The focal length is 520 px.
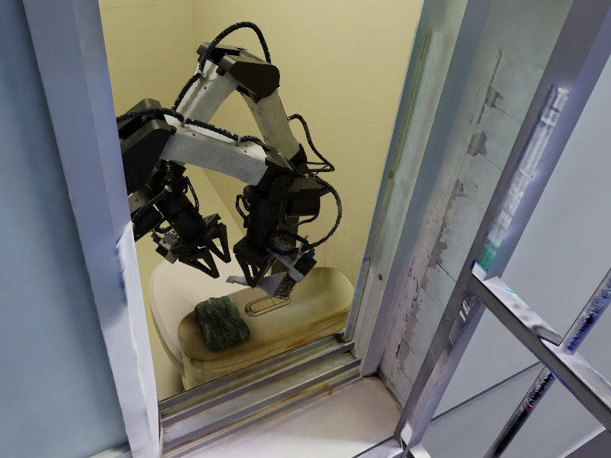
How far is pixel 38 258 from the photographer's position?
48.0 cm

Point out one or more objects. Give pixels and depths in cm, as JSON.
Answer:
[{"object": "green cloth", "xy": [214, 311], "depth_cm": 113.6}, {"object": "brush", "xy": [267, 283], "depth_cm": 103.2}]

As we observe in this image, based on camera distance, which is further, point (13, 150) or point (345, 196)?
point (345, 196)

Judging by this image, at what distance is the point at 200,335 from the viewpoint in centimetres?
111.1

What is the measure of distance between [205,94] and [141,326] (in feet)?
1.482

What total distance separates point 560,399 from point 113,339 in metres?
1.263

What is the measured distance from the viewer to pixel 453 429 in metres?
1.043

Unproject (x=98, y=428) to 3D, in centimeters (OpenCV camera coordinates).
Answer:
(-26.1, 25.2, 68.3)

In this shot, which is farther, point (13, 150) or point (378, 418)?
point (378, 418)

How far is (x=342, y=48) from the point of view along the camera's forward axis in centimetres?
143.1

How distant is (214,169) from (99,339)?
1.146 ft

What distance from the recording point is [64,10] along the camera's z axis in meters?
0.344

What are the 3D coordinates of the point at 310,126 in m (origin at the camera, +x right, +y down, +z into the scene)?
(0.017, -0.336, 1.711)

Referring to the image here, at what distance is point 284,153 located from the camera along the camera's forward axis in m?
1.124

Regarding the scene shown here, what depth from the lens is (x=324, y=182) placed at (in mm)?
1011

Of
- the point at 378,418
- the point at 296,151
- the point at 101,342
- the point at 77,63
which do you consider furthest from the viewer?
the point at 296,151

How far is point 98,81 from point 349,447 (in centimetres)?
67.3

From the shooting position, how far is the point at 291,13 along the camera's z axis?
1632 mm
